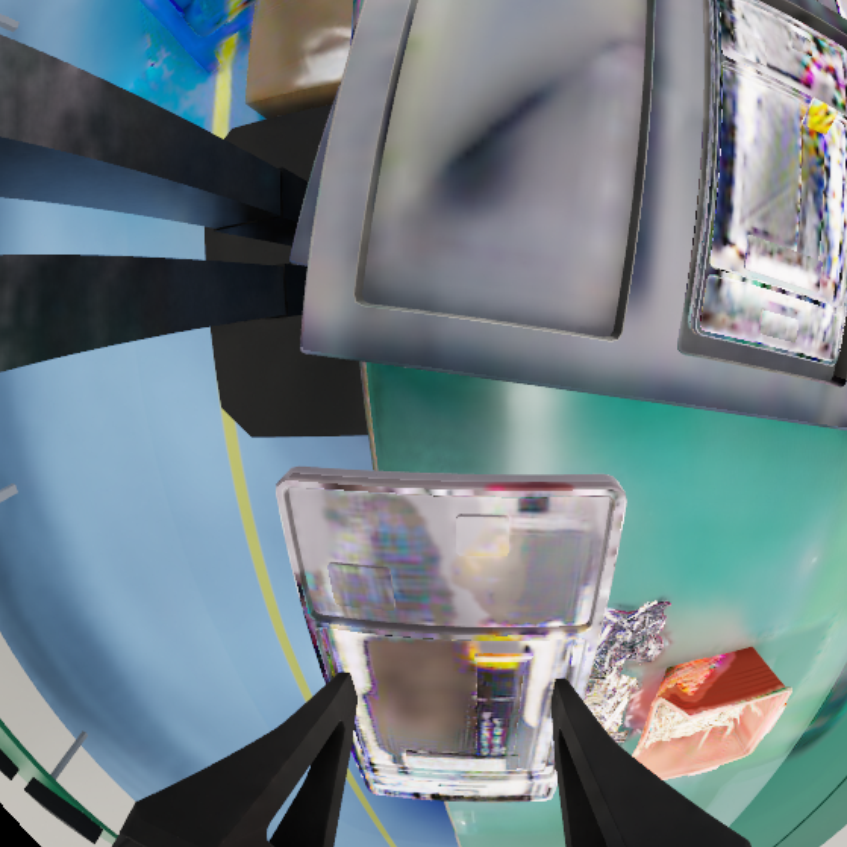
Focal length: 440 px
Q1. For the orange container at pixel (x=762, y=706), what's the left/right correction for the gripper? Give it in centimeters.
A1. right 26.4

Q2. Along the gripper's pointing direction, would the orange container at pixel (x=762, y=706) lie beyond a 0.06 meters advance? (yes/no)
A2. Yes

